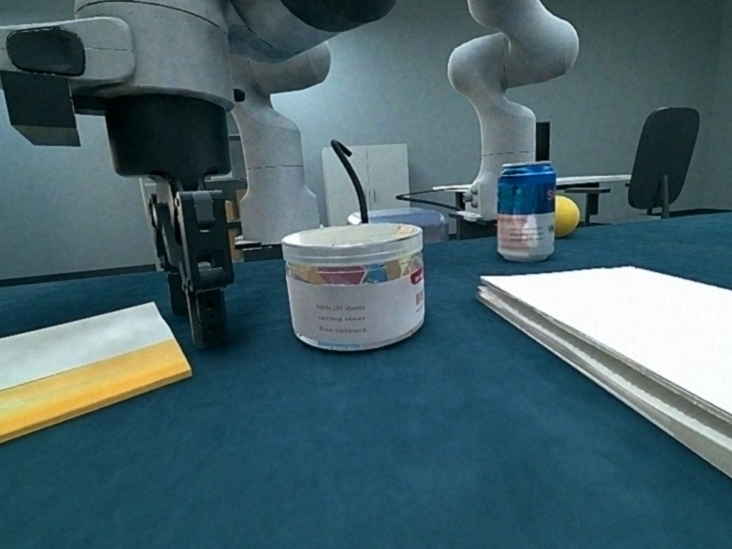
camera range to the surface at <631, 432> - 0.15 m
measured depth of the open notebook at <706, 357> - 0.16 m
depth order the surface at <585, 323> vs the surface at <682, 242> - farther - the surface at <682, 242>
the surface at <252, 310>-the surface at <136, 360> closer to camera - the surface at <136, 360>
